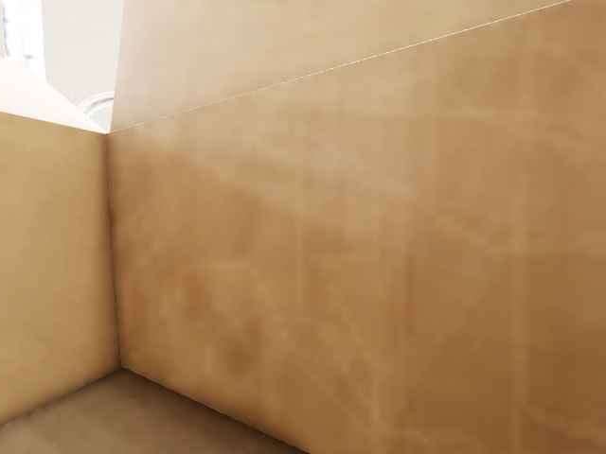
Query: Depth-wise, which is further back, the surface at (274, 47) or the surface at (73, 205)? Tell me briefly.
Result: I'd go with the surface at (73, 205).
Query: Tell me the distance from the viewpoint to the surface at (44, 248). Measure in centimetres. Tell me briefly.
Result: 15.1 centimeters or so.
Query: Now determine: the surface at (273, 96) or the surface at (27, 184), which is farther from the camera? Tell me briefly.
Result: It would be the surface at (27, 184).
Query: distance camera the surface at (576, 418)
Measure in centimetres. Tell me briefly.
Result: I'd estimate 8.7 centimeters.
